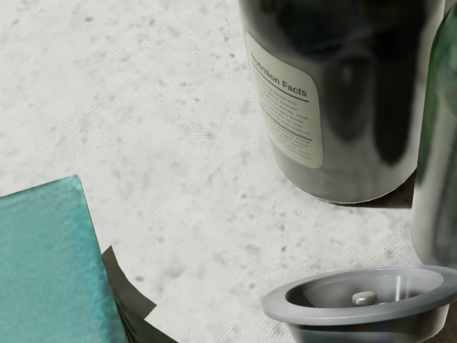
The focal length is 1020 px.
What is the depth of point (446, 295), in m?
0.450
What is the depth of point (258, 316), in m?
0.537
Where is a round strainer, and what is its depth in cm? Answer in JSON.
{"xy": [345, 320], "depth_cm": 43.9}
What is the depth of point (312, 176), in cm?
52.7
